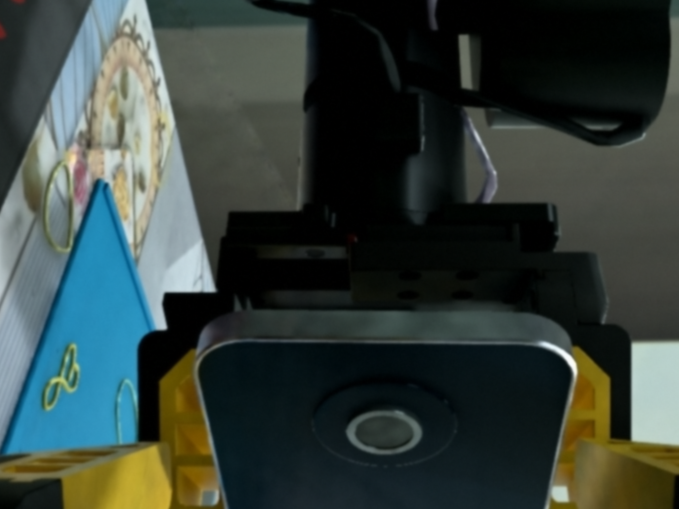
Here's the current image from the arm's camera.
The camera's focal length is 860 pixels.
> To point the jaws dead-on at the spot at pixel (240, 262), how much should they move horizontally and vertically in the end effector's frame? Give it in cm.
4.3 left, then 3.0 up
> What's the along-axis gap between the gripper tips and the spot at pixel (240, 262)? Give it in cm.
7.3
